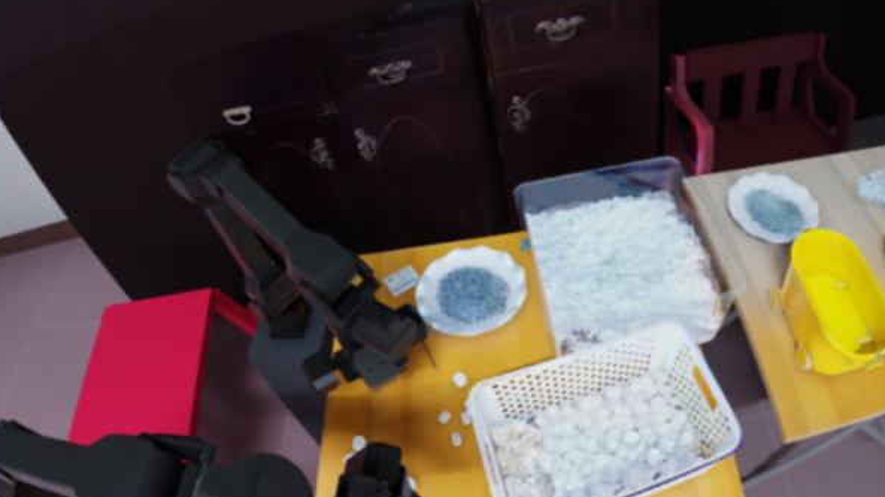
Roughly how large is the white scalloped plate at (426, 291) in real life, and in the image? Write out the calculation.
Actual size ≈ 19.1 cm
Opposite edges: (414, 291), (526, 291)
Size in the image = 526 − 414 = 112 px
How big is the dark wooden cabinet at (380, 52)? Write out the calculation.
Actual size ≈ 34.1 cm
Opposite edges: (313, 66), (469, 34)
Size in the image = √((469 − 313)² + (66 − 34)²) = 159 px
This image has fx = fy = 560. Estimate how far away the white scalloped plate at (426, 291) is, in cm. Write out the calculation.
Distance from the camera = focal length × actual size / size in the image = 560 × 19.1 / 112 = 95.5 cm
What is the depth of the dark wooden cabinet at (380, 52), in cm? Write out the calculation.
Distance from the camera = focal length × actual size / size in the image = 560 × 34.1 / 159 = 120.1 cm
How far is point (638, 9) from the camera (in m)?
1.041
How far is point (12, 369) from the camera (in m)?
1.768
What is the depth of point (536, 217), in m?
0.913
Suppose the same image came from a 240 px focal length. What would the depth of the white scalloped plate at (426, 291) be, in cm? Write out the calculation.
Distance from the camera = focal length × actual size / size in the image = 240 × 19.1 / 112 = 40.9 cm
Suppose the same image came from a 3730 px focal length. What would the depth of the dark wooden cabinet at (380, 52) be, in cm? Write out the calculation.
Distance from the camera = focal length × actual size / size in the image = 3730 × 34.1 / 159 = 800.0 cm
